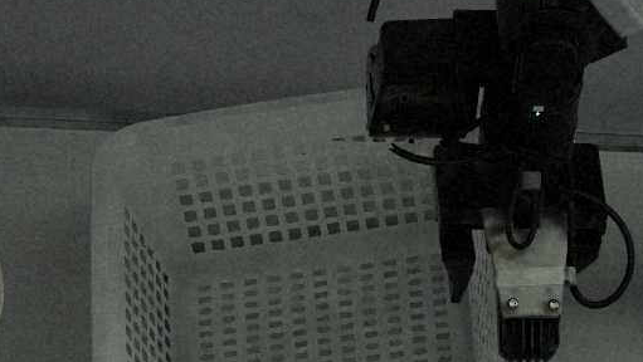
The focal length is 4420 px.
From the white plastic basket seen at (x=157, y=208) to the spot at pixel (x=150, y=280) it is 5 cm.
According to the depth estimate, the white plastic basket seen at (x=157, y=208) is 289 cm from the camera.
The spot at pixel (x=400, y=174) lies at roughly 295 cm from the camera.
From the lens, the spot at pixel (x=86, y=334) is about 290 cm away.
